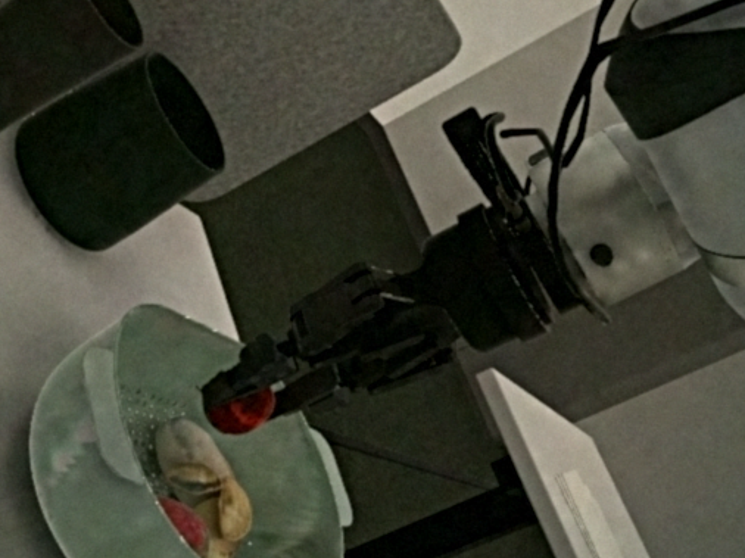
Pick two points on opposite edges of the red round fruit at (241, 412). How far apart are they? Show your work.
Actual size ~ 4.1 cm
Opposite edges: (206, 418), (272, 408)
Size in pixels = sqrt((272 - 206)**2 + (418 - 408)**2) = 67 px
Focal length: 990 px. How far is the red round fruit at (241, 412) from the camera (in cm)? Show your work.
Distance = focal length * actual size / size in pixels = 990 * 4.1 / 67 = 60.6 cm
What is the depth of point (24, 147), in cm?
73.9
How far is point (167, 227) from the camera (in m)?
0.95
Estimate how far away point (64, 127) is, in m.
0.73
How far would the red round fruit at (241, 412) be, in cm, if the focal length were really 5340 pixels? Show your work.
Distance = focal length * actual size / size in pixels = 5340 * 4.1 / 67 = 326.8 cm
